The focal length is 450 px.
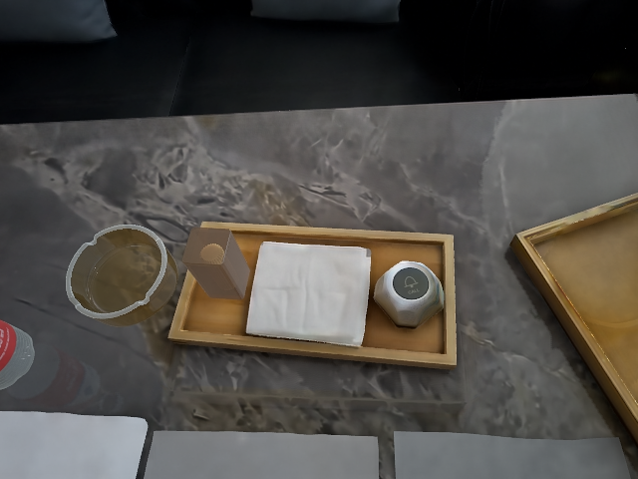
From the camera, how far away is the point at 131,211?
561 millimetres

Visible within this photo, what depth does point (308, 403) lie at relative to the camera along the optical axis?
1.396 ft

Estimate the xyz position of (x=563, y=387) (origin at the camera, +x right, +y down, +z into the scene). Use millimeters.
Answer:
(223, 135, 412)

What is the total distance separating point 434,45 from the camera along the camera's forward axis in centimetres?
109.8

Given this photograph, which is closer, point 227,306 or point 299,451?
point 299,451

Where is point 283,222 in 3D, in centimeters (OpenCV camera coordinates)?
(-4.1, -2.1, 53.1)

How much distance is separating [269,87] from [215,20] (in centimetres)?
32.9

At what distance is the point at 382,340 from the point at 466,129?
0.30m

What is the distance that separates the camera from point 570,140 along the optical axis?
553 mm

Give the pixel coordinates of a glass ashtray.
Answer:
(121, 287)

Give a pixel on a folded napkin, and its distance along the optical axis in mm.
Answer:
(299, 303), 449 mm

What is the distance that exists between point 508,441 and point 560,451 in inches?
1.65

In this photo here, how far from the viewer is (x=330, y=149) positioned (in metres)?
0.58

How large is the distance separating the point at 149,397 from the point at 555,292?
0.41 metres

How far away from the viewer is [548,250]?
1.561ft

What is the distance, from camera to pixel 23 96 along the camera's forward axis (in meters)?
1.13

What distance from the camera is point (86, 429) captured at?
430 mm

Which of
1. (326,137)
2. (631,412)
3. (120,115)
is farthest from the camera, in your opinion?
(120,115)

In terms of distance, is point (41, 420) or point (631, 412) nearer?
point (631, 412)
